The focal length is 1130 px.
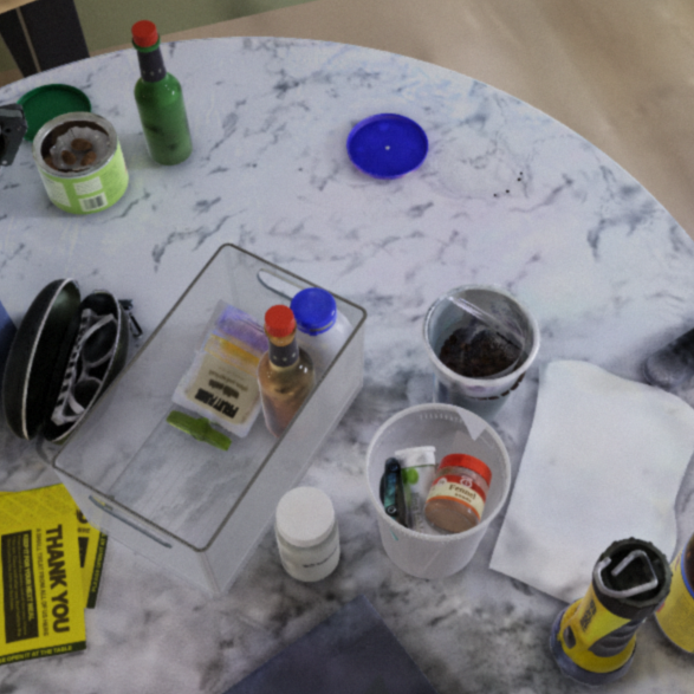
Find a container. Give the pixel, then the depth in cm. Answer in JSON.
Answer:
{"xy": [471, 305], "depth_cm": 97.2}

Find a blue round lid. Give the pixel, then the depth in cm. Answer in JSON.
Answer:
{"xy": [402, 156], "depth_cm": 121.4}

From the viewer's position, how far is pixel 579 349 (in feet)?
3.589

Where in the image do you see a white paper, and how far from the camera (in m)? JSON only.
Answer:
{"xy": [571, 499], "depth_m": 1.015}

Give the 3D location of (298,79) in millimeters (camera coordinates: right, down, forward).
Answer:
(-55, -303, 1275)

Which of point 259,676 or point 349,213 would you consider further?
point 349,213

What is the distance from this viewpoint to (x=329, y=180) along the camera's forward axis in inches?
47.33

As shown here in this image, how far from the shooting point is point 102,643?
96.0 centimetres

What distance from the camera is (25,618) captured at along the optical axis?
3.180 ft

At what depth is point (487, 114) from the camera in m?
1.246

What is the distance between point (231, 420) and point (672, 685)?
1.452ft

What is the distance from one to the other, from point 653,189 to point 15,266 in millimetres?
1328

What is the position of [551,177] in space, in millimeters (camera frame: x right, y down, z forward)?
(219, -181, 1200)

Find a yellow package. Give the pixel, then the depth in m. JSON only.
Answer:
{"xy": [30, 534], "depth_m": 1.005}

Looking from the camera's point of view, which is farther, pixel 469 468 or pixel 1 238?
pixel 1 238

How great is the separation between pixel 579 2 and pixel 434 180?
4.340 feet

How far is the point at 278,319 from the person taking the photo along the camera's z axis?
897 mm

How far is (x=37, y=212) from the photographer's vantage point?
3.893 ft

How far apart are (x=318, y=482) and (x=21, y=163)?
49.4 centimetres

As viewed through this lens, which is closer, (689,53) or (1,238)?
(1,238)

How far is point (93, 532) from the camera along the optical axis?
3.304 ft
